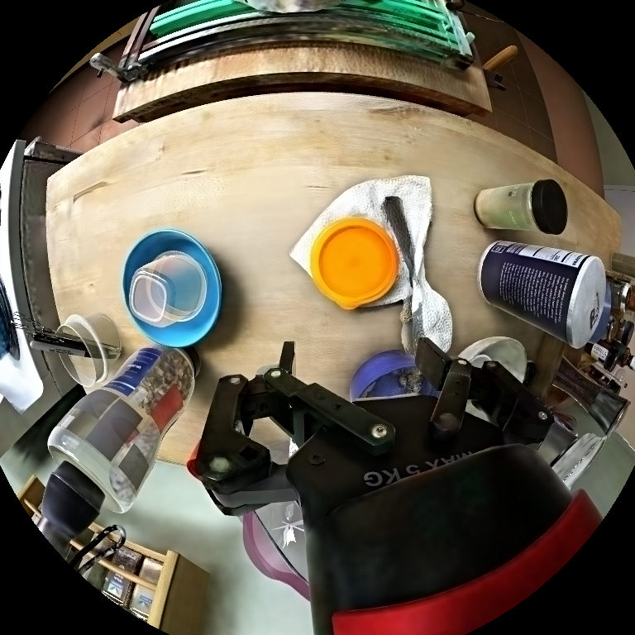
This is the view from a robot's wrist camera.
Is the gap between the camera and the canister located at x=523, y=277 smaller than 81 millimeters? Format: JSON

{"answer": false}

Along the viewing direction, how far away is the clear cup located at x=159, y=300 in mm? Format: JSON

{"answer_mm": 170}

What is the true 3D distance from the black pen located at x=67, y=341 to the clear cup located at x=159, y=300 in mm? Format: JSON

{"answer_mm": 189}

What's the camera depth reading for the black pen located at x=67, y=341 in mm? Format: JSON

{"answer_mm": 184}

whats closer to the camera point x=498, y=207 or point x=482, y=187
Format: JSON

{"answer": "point x=498, y=207"}

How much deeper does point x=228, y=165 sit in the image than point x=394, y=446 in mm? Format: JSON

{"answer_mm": 128}

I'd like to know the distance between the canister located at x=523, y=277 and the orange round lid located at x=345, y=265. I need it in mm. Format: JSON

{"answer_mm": 176}

